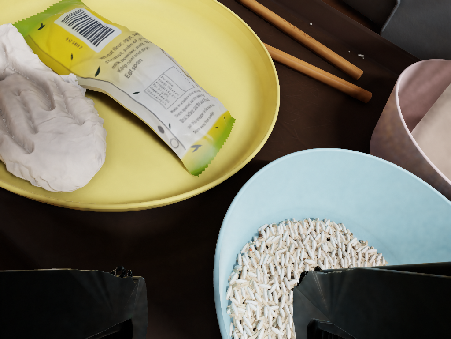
For alignment with the wooden chopstick near (289,31), the direction of travel is right.
For alignment with the spot at pixel (350,9), the direction of travel is right.
For alignment with the spot at pixel (167,99), the direction of travel is left.
For alignment with the spot at pixel (372,228), the direction of travel is right.
